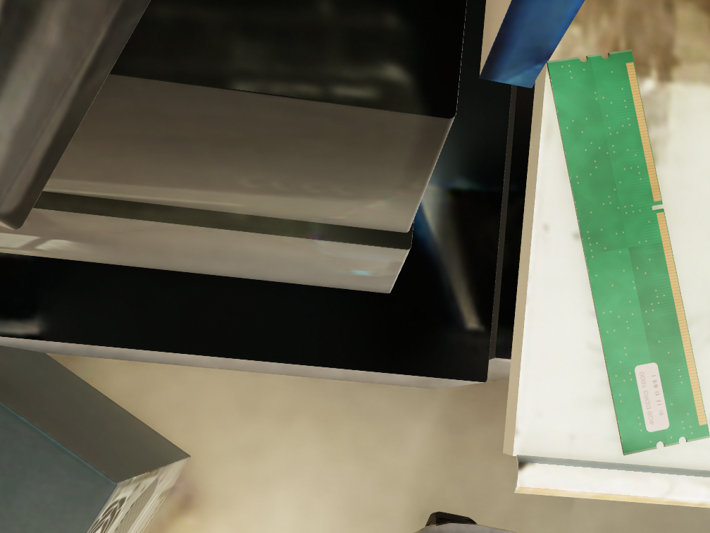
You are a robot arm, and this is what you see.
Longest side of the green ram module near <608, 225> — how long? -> About 13.3 cm
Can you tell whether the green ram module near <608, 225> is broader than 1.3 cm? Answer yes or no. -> Yes
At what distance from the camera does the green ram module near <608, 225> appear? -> About 28.2 cm
